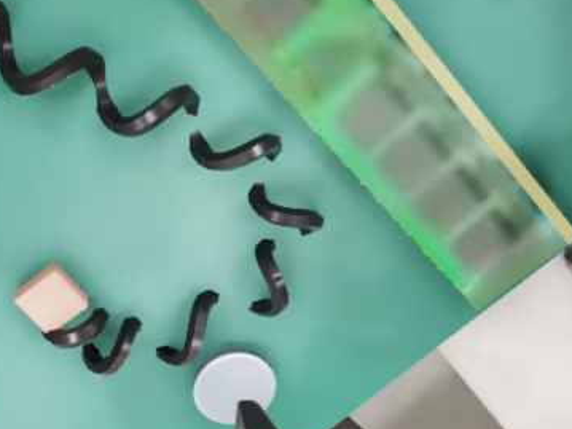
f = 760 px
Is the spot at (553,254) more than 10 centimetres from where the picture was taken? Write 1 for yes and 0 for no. 1
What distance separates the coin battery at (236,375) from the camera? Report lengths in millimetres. Approximately 180 millimetres.
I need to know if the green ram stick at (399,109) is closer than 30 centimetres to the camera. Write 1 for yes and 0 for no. 1
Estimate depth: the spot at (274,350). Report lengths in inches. Approximately 7.2 inches.
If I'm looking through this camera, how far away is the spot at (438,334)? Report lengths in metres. Approximately 0.194 metres.
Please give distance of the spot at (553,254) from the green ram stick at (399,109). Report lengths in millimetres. Approximately 54 millimetres.
